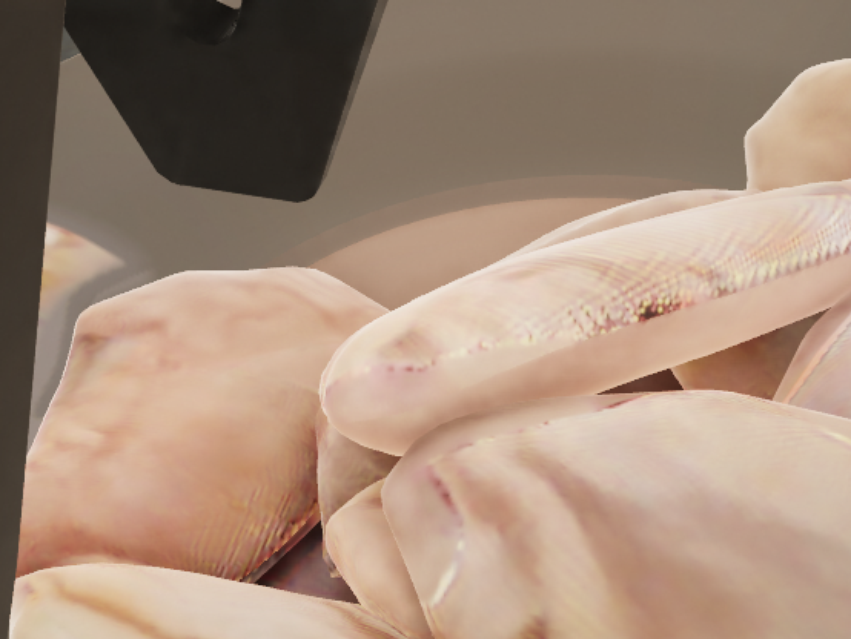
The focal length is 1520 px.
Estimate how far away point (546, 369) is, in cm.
17.4
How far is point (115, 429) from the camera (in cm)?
20.2
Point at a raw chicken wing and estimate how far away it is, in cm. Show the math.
Location: (748, 284)
Edge pixels: (600, 232), (646, 376)
Span in pixels = √((646 - 600)² + (376 - 232)²) = 151 px
Actual span ≈ 1.9 cm
Distance = focal length · actual span / span in pixels = 1520 · 1.9 / 151 = 19.1 cm
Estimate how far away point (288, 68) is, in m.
0.12
